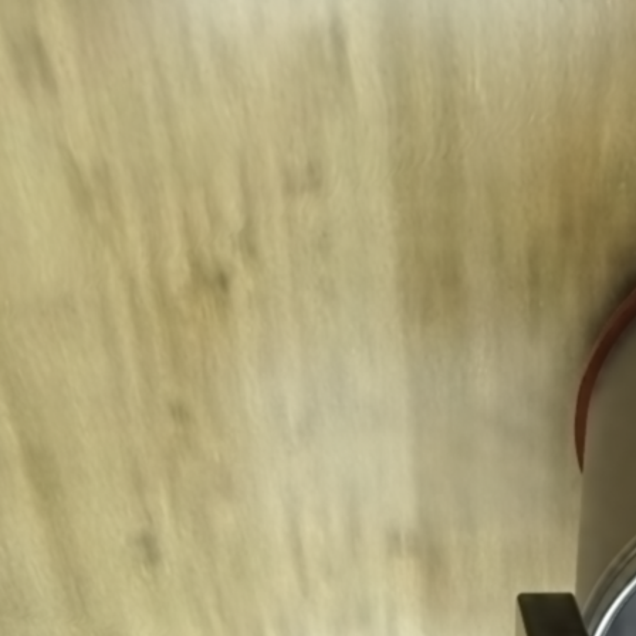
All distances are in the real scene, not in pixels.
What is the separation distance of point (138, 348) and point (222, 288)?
0.096 ft

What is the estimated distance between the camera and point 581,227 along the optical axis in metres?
0.277

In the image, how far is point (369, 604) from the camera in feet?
1.174

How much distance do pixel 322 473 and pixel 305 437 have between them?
12 mm

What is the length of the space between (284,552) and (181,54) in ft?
0.472

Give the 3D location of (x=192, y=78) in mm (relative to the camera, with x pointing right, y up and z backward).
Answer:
(-26, 50, -273)

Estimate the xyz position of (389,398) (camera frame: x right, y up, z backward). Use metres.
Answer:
(0.017, -0.019, -0.314)

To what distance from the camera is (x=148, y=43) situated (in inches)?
10.61

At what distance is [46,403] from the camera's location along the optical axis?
334mm

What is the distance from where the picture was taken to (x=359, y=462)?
0.328 metres

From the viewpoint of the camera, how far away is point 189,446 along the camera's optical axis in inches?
13.15

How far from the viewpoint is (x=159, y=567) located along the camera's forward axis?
0.362 metres

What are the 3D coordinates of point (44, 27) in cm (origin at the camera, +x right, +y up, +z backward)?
(-5.6, 6.0, -27.2)

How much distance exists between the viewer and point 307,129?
0.902 feet

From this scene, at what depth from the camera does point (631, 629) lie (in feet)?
0.916
